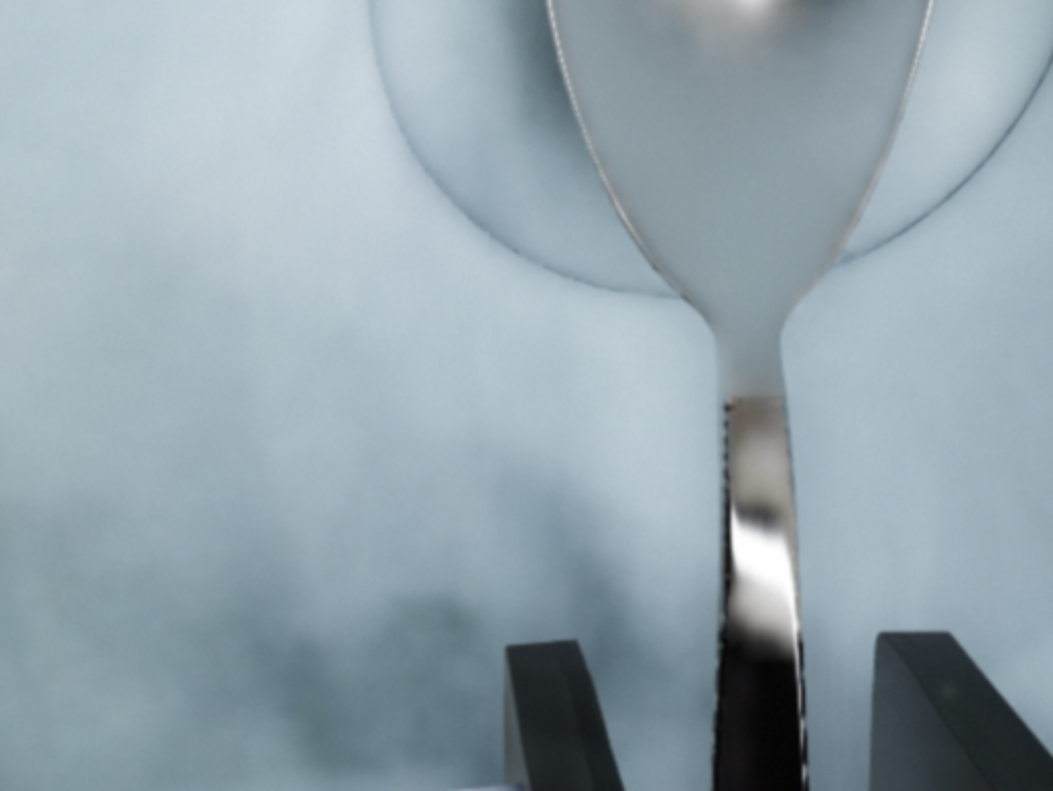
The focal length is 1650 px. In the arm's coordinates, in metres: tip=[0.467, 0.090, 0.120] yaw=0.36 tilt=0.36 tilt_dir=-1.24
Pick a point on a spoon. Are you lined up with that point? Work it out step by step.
Spoon: at (706, 5)
Spot straight below the gripper: (675, 509)
Error right in the picture ≈ 0.000 m
Error up in the picture ≈ 0.059 m
Picture right, in the arm's axes = (cos(yaw), sin(yaw)) = (cos(0.36), sin(0.36)) = (0.936, 0.352)
Picture up, in the arm's axes = (-sin(yaw), cos(yaw)) = (-0.352, 0.936)
Move = error right × picture right + error up × picture up = 0.000 × (0.936, 0.352) + 0.059 × (-0.352, 0.936) = (-0.021, 0.055) m
Target = tip + move = (0.467, 0.090) + (-0.021, 0.055) = (0.446, 0.145) m
Distance to move = √((-0.021)² + 0.055²) = 0.059 m
Lined up (within 0.02 m)? 0.059 ≥ 0.02, so no
